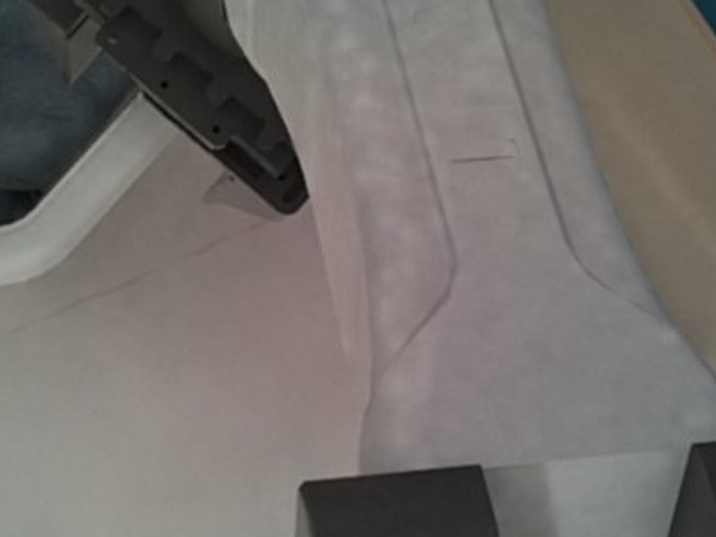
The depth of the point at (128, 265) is 84.0 centimeters.
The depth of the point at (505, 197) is 40.6 centimeters.
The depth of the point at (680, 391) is 37.6 centimeters.
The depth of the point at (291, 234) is 85.3 centimeters.
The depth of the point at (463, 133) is 41.7 centimeters.
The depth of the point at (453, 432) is 36.8 centimeters.
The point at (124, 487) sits 80.6 centimeters from the camera.
